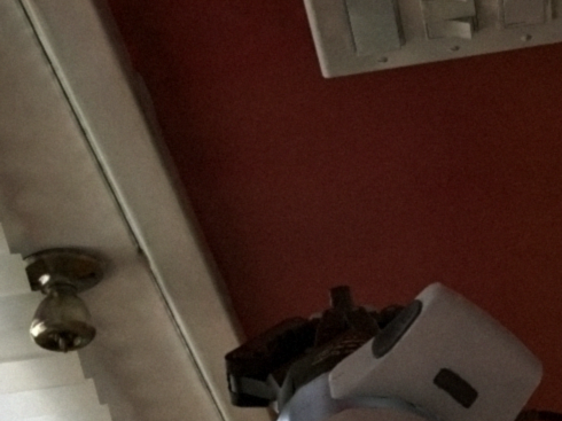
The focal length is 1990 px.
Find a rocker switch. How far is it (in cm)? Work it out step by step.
Location: (375, 37)
Opposite edges: (352, 26), (395, 17)
Size in the image = √((395 − 352)² + (26 − 17)²) = 44 px
True size ≈ 2.7 cm
Distance from the camera = focal length × true size / size in the image = 1990 × 2.7 / 44 = 122.1 cm
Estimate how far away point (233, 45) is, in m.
1.24
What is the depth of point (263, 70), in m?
1.26
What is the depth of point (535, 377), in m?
0.88
